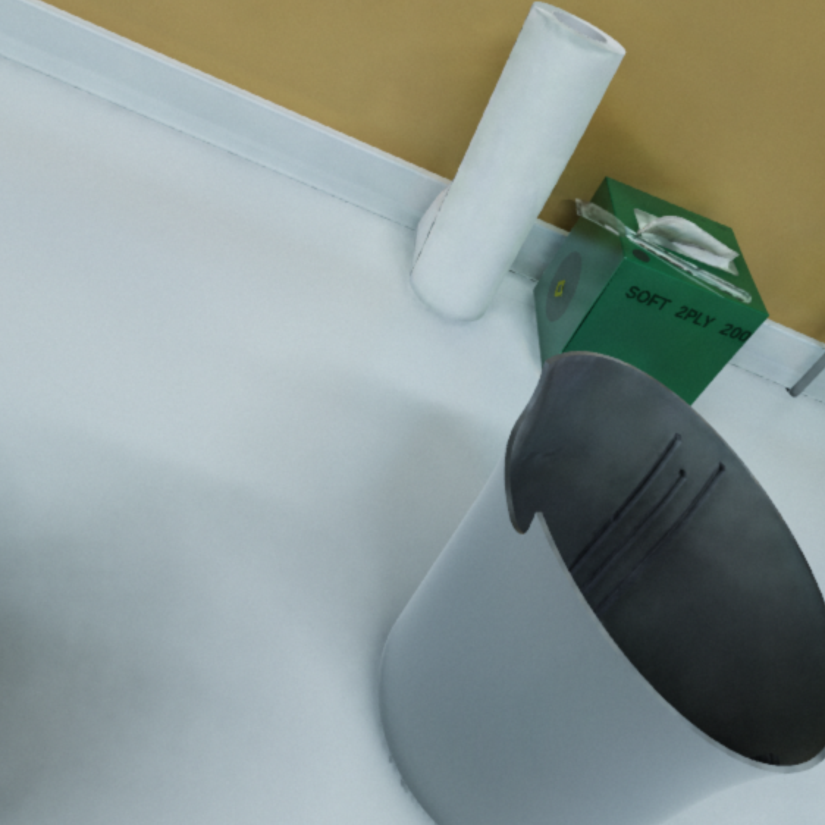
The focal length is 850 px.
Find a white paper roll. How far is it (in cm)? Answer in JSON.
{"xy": [555, 72], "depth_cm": 50.9}
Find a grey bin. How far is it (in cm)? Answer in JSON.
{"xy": [510, 712], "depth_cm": 30.8}
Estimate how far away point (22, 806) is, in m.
0.310
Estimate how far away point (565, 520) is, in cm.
43.5
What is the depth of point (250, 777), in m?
0.349
